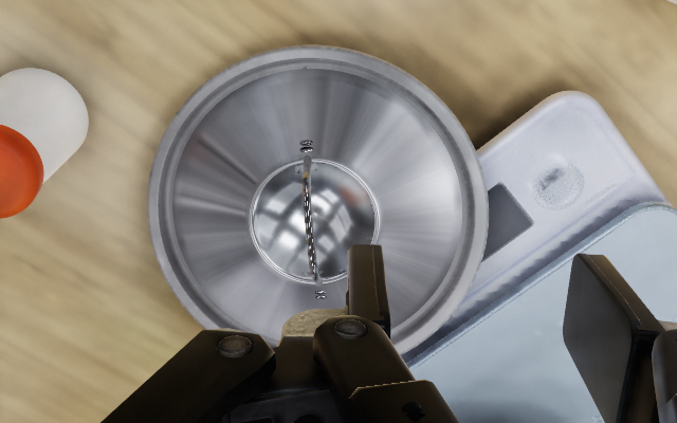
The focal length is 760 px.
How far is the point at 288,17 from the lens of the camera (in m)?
0.254

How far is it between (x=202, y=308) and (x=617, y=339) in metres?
0.178

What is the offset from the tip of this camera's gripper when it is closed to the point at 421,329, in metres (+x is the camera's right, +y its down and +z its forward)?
(0.001, 0.027, 0.107)

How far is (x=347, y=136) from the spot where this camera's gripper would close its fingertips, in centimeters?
10.2

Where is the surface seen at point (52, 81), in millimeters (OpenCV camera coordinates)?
(-94, -43, 250)

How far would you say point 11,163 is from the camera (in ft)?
0.699

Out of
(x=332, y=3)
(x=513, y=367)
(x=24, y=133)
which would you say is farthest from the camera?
(x=513, y=367)

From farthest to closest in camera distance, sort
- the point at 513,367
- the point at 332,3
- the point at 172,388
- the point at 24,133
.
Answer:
the point at 513,367 > the point at 332,3 > the point at 24,133 > the point at 172,388

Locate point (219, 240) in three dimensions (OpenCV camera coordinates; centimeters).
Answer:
(-4.3, 1.1, 27.6)

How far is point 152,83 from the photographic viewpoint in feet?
0.856

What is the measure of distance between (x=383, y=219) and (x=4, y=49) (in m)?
0.140

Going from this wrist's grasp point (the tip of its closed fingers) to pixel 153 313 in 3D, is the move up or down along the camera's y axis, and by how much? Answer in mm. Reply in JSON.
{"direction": "down", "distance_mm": 25}

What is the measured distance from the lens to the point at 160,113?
0.266 m

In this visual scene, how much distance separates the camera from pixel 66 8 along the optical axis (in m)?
0.248

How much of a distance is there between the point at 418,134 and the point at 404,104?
0.012 m

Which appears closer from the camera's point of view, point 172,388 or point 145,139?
point 172,388

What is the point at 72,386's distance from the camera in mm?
317

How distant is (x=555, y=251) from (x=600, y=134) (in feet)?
0.155

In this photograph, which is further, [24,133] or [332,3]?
[332,3]

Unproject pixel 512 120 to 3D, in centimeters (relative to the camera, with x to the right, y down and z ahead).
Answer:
(6.4, -3.4, 27.7)

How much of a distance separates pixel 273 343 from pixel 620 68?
6.41 inches

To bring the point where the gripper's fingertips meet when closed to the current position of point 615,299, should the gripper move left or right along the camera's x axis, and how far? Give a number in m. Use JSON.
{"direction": "right", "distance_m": 0.022}

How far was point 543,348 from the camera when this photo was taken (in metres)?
0.291

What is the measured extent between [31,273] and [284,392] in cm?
20.6

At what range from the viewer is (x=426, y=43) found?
10.32 inches

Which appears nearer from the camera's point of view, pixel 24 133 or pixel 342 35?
pixel 24 133

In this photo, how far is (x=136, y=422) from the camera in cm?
9.8
